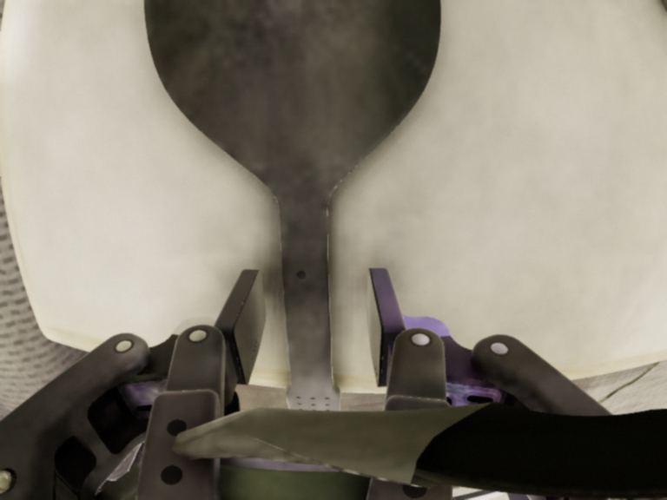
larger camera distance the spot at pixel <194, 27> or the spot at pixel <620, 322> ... The spot at pixel <620, 322>
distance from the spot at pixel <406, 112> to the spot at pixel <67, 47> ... 13.5 cm
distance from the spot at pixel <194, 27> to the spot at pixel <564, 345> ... 20.8 cm
